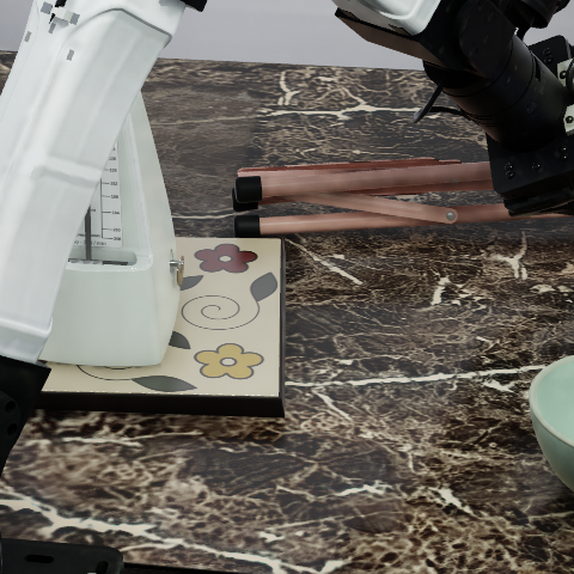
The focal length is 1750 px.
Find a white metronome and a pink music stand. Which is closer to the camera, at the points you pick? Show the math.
White metronome: at (126, 310), depth ≈ 107.8 cm
Pink music stand: at (350, 189), depth ≈ 124.5 cm
Depths: 107.8 < 124.5
Answer: white metronome
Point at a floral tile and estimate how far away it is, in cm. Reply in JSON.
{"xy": [207, 339], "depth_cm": 112.1}
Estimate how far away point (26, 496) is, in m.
1.007
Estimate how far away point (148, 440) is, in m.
1.054
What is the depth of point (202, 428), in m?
1.064
